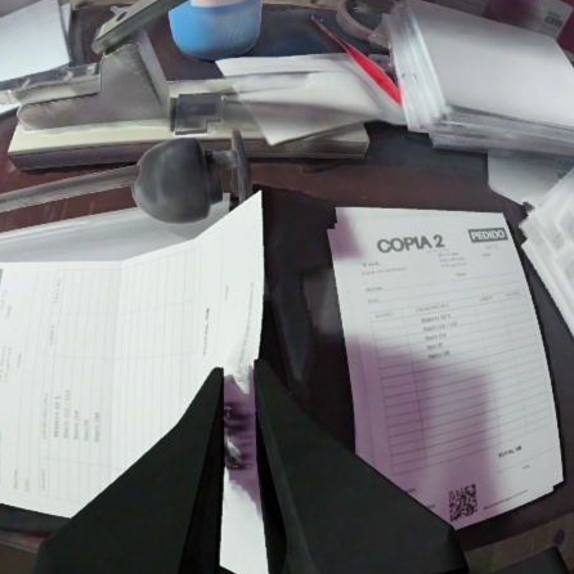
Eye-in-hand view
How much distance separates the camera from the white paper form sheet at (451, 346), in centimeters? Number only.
22.5
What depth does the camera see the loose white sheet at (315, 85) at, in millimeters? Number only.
266
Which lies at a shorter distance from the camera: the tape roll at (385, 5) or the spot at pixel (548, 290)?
spot at pixel (548, 290)
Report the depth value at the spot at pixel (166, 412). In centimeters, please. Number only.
15.7
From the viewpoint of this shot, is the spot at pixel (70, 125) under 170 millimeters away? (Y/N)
N.
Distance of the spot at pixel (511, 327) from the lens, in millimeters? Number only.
235
